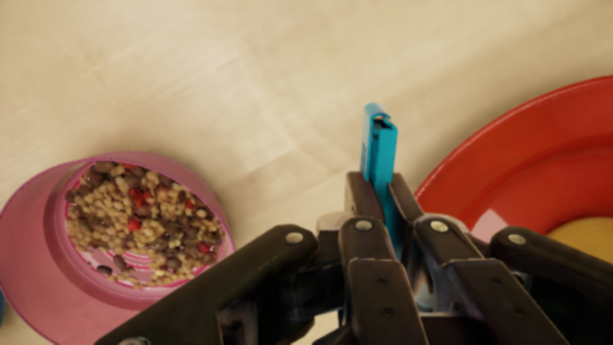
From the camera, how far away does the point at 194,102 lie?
0.254m

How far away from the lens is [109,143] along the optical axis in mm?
261

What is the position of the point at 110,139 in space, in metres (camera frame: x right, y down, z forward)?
(-0.107, -0.018, 0.260)

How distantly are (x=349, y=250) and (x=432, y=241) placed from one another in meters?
0.022

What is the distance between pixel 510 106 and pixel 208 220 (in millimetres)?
178

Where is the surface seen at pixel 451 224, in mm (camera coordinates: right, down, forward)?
(38, 14, 125)

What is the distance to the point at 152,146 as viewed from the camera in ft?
0.862

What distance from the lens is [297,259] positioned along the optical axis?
11.1cm

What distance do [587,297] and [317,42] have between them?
0.178 meters

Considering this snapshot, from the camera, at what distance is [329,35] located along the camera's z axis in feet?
0.801

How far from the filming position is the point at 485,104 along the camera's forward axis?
0.857 feet

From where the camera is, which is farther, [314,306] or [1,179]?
[1,179]

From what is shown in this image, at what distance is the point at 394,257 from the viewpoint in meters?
0.110

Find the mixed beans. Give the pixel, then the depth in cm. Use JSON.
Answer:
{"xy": [150, 226], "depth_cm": 26.7}

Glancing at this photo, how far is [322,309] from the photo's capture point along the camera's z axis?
12.1cm

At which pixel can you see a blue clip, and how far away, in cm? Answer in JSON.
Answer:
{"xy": [378, 148], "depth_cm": 15.1}

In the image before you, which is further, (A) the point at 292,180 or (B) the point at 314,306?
(A) the point at 292,180

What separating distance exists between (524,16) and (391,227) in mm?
161

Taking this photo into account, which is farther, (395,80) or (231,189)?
(231,189)
